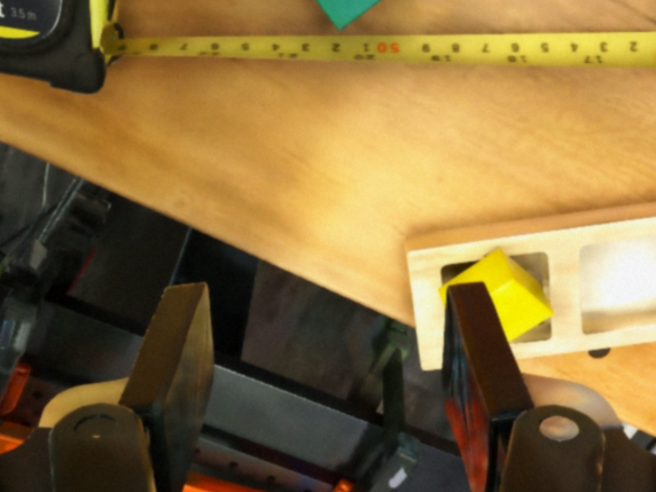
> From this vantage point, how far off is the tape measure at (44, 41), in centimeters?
25.9 cm
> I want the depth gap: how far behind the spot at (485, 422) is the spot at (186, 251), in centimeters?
65.8 cm
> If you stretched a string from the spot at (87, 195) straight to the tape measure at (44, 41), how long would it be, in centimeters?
29.4 cm
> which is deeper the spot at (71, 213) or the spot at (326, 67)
the spot at (71, 213)
